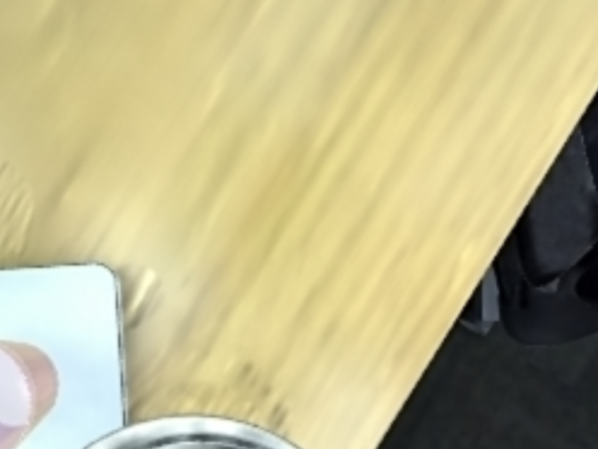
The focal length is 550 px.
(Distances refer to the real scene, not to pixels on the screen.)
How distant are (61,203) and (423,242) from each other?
0.269 meters

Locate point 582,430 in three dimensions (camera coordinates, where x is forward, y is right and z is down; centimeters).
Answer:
(124.5, 59.5, 45.7)

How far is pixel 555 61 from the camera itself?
1.523ft

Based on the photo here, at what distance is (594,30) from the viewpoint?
1.550ft

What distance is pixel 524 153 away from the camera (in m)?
0.450

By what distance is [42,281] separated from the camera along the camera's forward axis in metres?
0.355

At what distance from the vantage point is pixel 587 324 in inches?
30.30

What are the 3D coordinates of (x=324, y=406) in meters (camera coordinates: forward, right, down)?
(0.397, 0.016, 0.136)

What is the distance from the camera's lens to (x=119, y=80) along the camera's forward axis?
0.412m

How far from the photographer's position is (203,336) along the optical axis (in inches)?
15.42

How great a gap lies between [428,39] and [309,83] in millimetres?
94

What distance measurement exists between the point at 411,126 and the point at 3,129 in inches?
11.93

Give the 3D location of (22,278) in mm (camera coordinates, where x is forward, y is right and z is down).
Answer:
(353, -193, 38)

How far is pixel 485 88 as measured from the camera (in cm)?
45.3

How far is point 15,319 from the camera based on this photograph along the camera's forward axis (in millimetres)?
348
